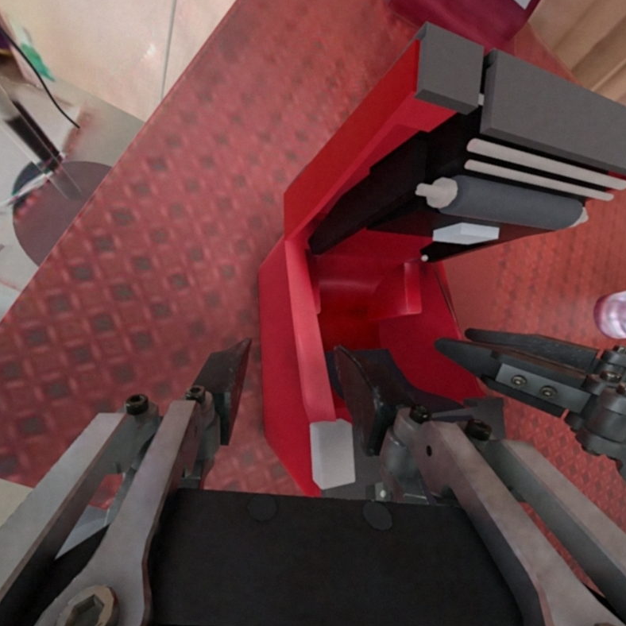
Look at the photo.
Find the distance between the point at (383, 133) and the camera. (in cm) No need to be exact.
8 cm
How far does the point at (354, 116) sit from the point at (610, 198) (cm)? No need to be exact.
9 cm
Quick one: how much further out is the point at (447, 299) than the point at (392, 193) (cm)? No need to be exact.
10 cm
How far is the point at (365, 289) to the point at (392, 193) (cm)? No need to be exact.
13 cm
